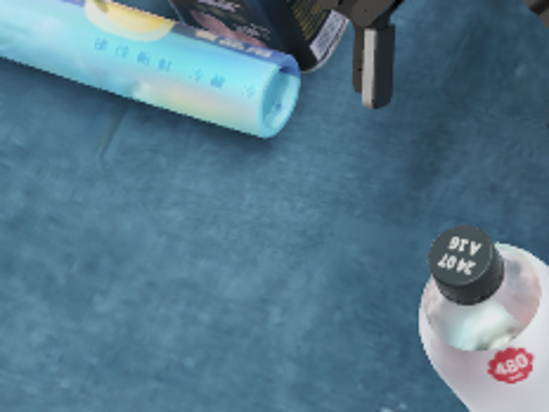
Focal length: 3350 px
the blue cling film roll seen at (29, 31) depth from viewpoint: 5.9ft
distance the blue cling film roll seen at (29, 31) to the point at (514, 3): 0.8ft
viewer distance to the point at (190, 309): 5.6ft
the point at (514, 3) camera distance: 5.7ft
